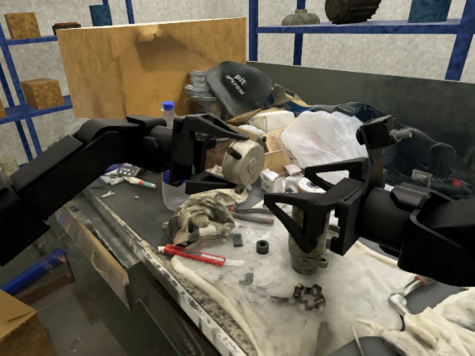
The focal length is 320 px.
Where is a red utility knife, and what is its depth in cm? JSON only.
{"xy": [204, 256], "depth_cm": 62.4}
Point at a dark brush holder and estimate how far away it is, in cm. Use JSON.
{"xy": [303, 303], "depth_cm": 50.3}
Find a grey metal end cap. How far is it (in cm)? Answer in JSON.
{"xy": [244, 170], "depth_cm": 42.6}
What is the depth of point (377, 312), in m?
0.499
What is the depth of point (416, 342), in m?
0.428
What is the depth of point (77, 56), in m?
1.111
